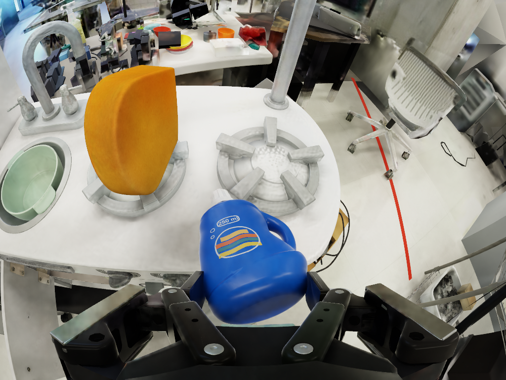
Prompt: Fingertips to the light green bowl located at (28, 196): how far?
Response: 14.8 inches

